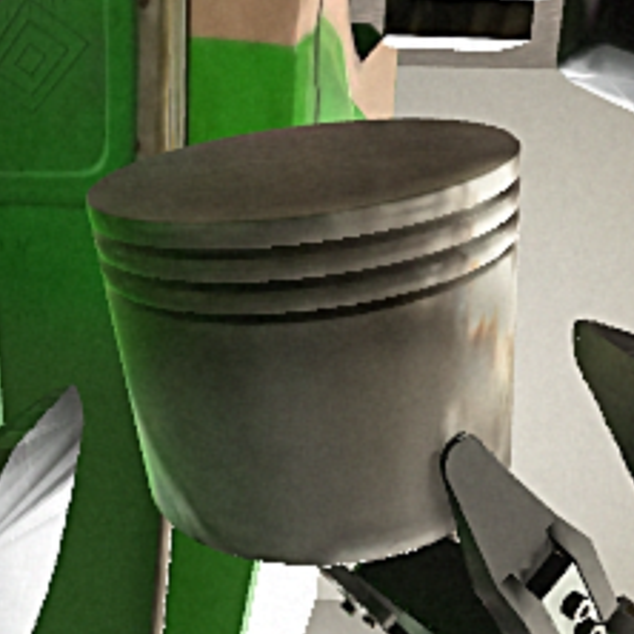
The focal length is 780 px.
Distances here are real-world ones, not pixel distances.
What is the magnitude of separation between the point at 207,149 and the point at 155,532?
0.804 m

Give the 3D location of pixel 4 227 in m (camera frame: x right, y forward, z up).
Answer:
(-0.345, 0.844, 0.096)

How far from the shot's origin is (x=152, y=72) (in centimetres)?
82.2

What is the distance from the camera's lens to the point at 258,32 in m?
0.810

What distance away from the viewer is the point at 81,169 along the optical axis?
0.834 metres

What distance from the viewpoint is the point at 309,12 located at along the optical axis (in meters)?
0.820

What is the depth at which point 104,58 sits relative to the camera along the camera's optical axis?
2.680 ft

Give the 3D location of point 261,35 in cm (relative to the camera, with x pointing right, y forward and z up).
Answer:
(-6.0, 81.0, 27.4)

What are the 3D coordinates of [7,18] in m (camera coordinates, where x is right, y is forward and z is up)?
(-0.316, 0.803, 0.297)

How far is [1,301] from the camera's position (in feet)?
2.825

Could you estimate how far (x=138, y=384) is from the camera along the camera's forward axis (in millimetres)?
137

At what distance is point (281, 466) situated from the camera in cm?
12.6

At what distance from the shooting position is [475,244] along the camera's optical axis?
126 mm
